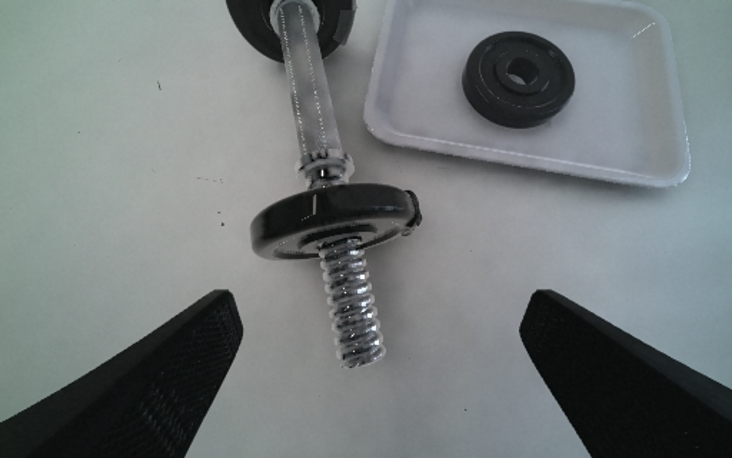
Where along the depth axis is the black plate at [339, 212], counting from the camera, in cm? Return JSON.
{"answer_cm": 10.1}
Depth of point [461, 438] from the viewer, in cm? Return JSON.
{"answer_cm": 16.3}
So how far is the dumbbell bar at [325, 150] from point [226, 298], in cm? Return JSON.
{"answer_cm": 9.5}
What's the straight distance from point [170, 221] over to the black plate at [339, 212], in cm? Return JSON.
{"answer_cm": 17.6}
From the camera's viewpoint, is point [23, 325] closer in than the dumbbell bar at [325, 150]? Return JSON.
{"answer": false}
Which sits closer to the camera, point [634, 387] or point [483, 369], in this frame? Return JSON.
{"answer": "point [634, 387]"}
For this image, is the camera closer to point [279, 208] or not, when compared with point [226, 298]? Return JSON.
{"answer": false}
distance point [634, 387] and point [483, 369]
I need it in cm. Return JSON.
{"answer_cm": 14.1}
